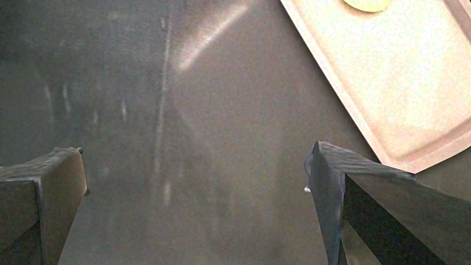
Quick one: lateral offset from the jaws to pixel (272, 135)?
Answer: right by 4.6 centimeters
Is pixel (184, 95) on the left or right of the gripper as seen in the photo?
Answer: left
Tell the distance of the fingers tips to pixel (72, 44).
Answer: 30.8 centimeters
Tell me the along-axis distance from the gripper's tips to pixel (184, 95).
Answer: 24.1 centimeters
